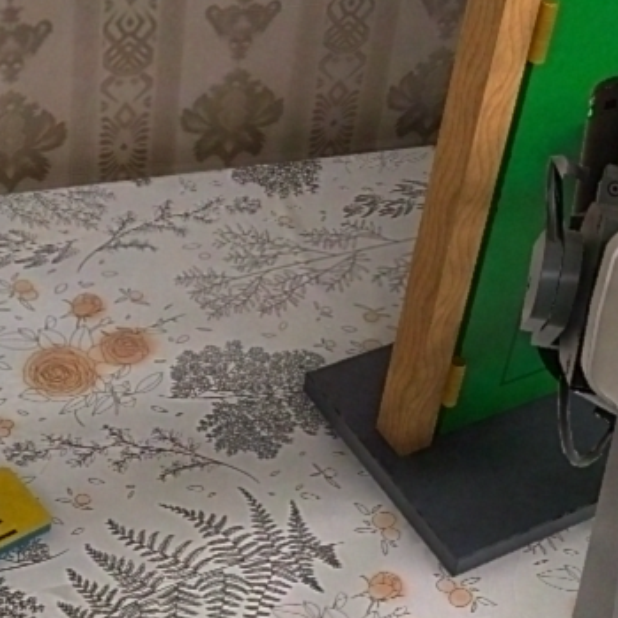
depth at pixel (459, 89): 78.2 centimetres.
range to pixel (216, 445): 93.5 centimetres.
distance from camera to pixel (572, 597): 88.6 centimetres.
